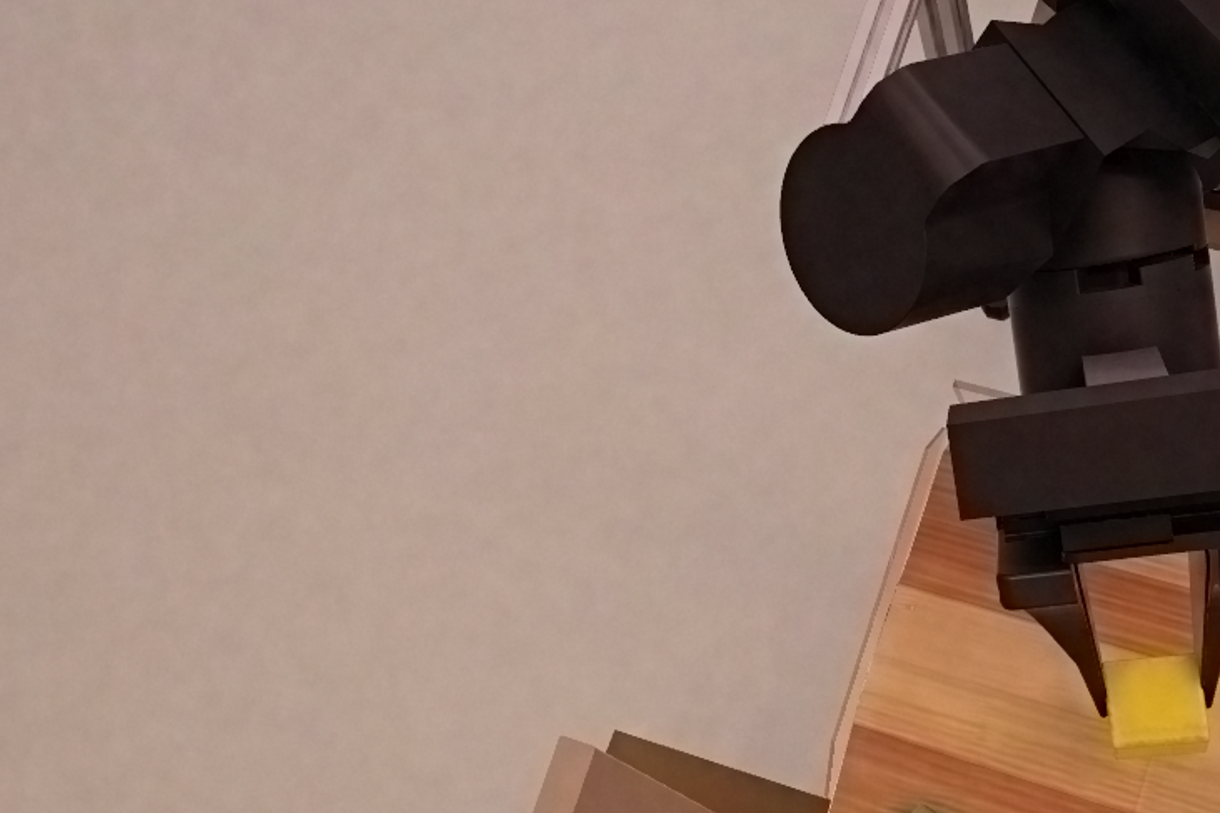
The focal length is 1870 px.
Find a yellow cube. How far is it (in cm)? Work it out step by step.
Pixel: (1170, 703)
Opposite edges: (1151, 657), (1162, 756)
Apparent size = sqrt((1162 - 1151)^2 + (756 - 657)^2) = 100 px
True size: about 3.4 cm
Distance = focal length * true size / apparent size = 1870 * 3.4 / 100 = 63.6 cm
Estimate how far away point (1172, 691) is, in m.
0.597
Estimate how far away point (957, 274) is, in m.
0.482
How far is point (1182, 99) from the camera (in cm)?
49.7
